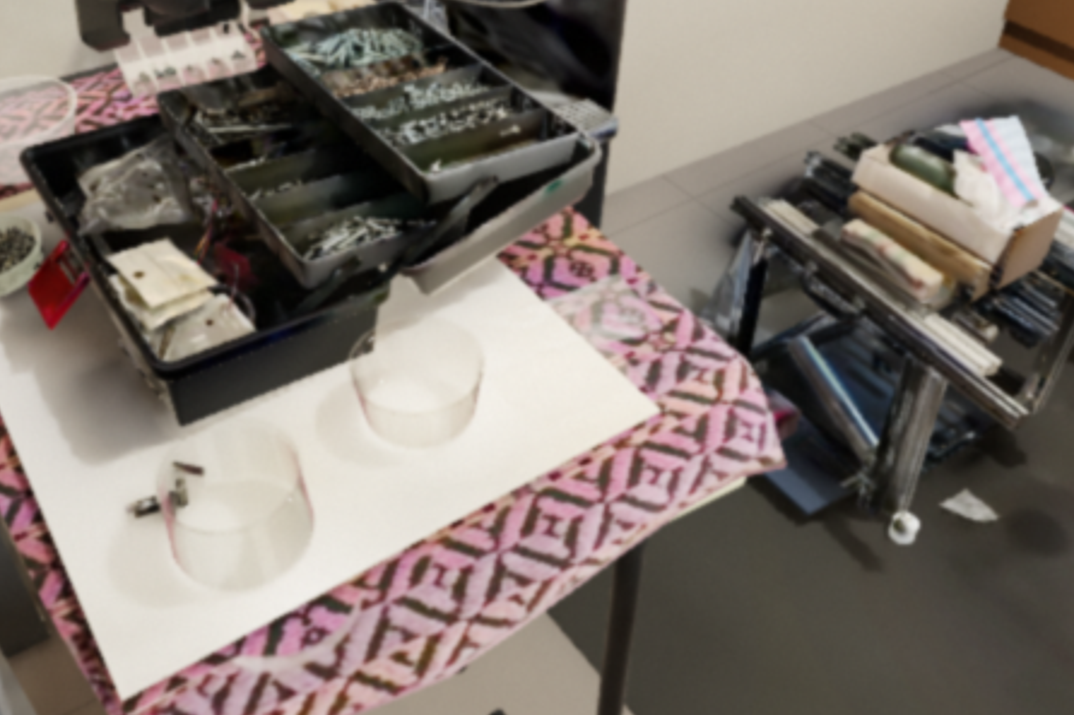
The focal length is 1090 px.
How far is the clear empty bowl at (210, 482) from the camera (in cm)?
68.0
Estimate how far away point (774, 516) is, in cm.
161.2
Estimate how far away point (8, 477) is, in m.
0.76
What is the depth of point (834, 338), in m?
1.83
